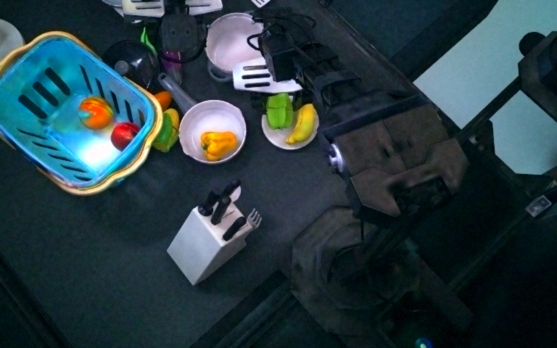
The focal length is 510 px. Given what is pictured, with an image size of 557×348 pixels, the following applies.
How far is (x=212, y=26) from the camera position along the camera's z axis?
3.004ft

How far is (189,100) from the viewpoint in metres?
0.901

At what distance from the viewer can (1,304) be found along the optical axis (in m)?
0.777

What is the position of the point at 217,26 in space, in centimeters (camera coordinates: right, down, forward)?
(-11.0, -26.5, 92.2)

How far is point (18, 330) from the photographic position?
2.493 feet

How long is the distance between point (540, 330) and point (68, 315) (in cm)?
68.7

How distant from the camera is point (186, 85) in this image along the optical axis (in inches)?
37.03

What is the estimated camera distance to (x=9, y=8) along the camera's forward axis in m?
0.982

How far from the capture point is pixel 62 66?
86.9 centimetres

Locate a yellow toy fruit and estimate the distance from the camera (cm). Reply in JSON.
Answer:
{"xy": [307, 119], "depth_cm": 87.9}

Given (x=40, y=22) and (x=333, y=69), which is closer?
(x=333, y=69)

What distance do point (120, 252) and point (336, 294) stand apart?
370mm

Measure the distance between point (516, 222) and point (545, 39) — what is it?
0.351m

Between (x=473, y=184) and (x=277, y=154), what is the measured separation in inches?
13.65

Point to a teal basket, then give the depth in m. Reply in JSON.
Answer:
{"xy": [101, 151], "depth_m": 0.903}

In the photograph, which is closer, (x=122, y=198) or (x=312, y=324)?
(x=312, y=324)

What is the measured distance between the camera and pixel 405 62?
1100 mm

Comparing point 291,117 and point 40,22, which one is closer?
point 291,117

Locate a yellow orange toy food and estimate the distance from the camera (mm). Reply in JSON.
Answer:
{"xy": [216, 145], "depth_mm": 857}

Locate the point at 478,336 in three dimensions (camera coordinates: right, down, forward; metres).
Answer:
(0.286, 0.232, 0.734)

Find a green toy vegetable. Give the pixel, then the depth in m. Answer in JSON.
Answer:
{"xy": [283, 117], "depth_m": 0.860}
